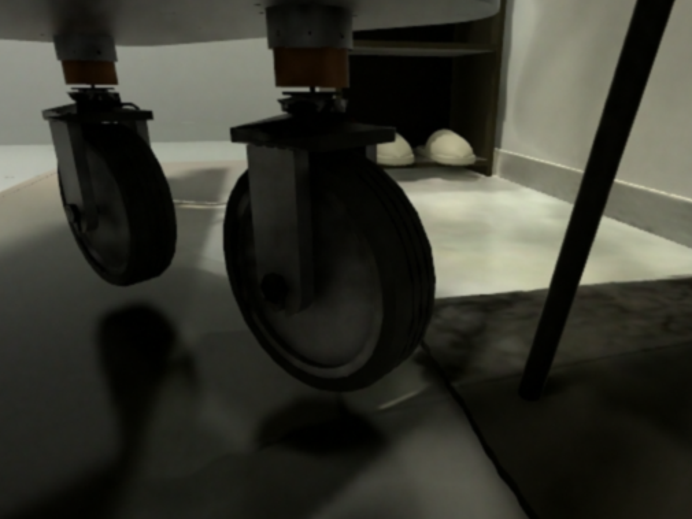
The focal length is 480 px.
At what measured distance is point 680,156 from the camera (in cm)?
72.4

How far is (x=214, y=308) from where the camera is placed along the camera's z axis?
0.55 meters

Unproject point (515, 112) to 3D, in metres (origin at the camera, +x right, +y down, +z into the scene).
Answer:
(0.435, -0.375, 1.199)

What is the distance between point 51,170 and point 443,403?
1.45 metres

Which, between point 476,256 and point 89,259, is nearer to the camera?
point 89,259

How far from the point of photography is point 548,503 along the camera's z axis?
270 millimetres

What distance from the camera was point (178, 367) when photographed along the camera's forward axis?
17.19 inches

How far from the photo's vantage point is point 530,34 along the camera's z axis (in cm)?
110.6

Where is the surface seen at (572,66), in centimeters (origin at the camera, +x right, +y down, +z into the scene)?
(47.1, -40.2, 96.7)

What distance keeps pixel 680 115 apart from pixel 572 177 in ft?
0.90

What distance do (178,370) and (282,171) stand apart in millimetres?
230

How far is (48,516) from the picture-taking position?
0.29 m

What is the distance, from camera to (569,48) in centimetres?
97.2

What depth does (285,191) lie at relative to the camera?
11.76 inches

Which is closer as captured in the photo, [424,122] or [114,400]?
[114,400]

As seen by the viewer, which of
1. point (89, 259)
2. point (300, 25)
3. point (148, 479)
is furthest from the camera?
point (89, 259)

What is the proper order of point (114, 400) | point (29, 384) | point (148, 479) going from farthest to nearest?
point (29, 384)
point (114, 400)
point (148, 479)

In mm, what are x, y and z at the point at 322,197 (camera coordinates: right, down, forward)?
(-14, -40, 313)

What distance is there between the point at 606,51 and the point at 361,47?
21.23 inches

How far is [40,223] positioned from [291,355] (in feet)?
2.41

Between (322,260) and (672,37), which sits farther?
(672,37)

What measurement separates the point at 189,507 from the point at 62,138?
389mm

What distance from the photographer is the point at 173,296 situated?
58.3 cm
